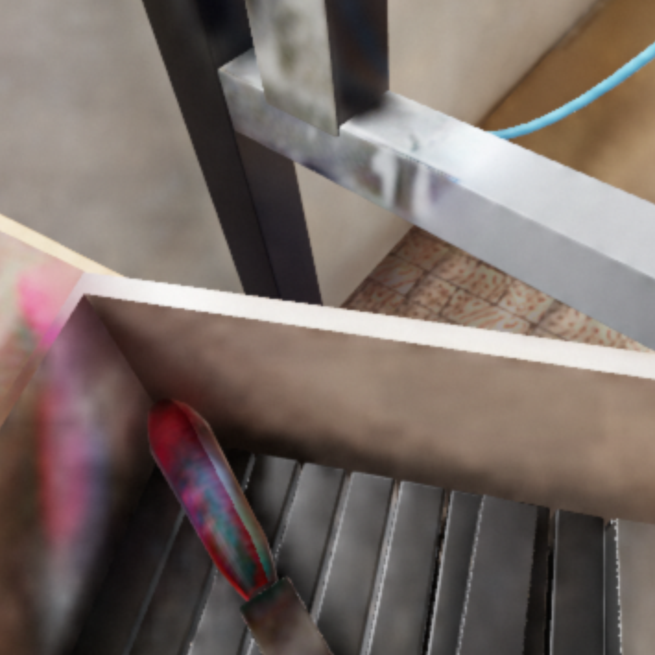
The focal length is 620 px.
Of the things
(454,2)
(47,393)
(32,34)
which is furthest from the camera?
(454,2)

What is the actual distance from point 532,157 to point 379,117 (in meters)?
0.110

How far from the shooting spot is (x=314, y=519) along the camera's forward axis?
0.162 m

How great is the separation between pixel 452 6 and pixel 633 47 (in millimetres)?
743

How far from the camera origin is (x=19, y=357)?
13.2 cm

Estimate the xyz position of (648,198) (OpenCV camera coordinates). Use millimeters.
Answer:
(638, -255, 1199)

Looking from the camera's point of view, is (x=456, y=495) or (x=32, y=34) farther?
(x=32, y=34)

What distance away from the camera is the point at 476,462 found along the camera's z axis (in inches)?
6.30

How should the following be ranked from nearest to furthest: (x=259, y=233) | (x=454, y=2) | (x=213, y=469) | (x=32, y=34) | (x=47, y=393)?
(x=47, y=393) → (x=213, y=469) → (x=32, y=34) → (x=259, y=233) → (x=454, y=2)

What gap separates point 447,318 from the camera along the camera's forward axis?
1.168m

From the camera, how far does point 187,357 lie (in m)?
0.154

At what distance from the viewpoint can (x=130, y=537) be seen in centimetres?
16.4

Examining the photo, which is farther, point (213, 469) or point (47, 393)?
point (213, 469)

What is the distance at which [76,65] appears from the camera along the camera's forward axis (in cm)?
56.6

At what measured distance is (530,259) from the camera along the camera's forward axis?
0.384 metres

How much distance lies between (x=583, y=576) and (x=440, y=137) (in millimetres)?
329

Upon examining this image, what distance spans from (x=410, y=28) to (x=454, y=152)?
672mm

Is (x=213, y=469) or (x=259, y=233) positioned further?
(x=259, y=233)

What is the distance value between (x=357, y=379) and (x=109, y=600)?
8.4 centimetres

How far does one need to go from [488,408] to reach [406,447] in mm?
32

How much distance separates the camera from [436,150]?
408mm

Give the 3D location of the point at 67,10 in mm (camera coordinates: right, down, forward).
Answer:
(-214, -262, 539)

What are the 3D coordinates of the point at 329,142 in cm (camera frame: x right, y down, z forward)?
(0.3, -13.2, 45.1)
